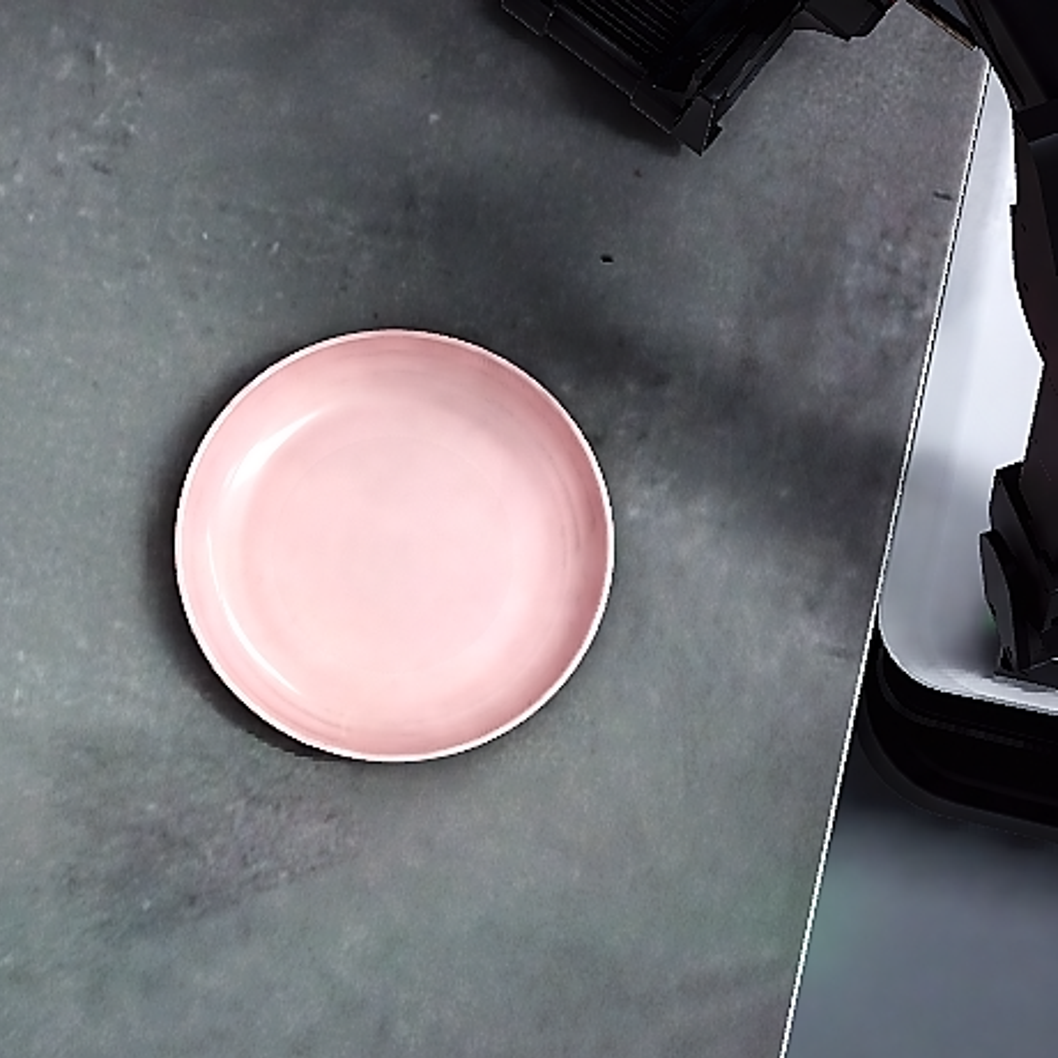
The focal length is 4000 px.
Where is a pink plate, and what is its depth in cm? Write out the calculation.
Pixel: (415, 525)
Endpoints: (239, 391), (547, 699)
Apparent size = √((547 - 239)² + (699 - 391)²) = 436 px
Real size ≈ 19.7 cm
Distance = focal length × real size / apparent size = 4000 × 19.7 / 436 = 180.7 cm
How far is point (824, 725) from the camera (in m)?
1.80
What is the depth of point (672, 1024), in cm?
178.4
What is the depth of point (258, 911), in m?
1.80
